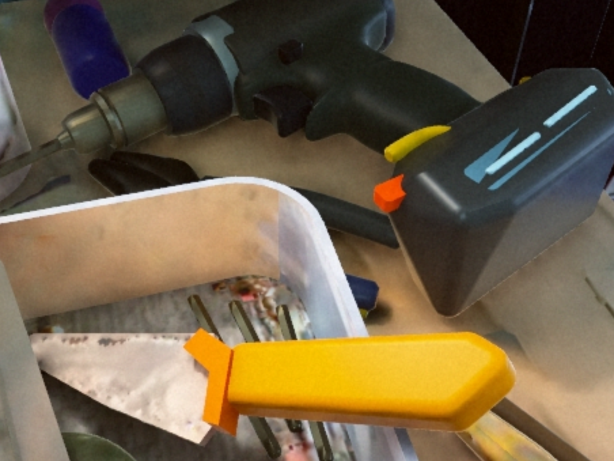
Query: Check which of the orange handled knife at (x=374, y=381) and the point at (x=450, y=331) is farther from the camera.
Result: point at (x=450, y=331)
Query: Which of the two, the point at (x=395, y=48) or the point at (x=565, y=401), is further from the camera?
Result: point at (x=395, y=48)
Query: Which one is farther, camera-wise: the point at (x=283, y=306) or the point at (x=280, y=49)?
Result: point at (x=280, y=49)
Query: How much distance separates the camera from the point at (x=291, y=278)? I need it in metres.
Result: 0.277
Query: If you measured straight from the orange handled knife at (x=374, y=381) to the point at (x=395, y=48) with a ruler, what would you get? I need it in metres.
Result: 0.302
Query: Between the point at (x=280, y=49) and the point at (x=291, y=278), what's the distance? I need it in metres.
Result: 0.139
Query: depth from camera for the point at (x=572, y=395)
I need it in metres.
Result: 0.294
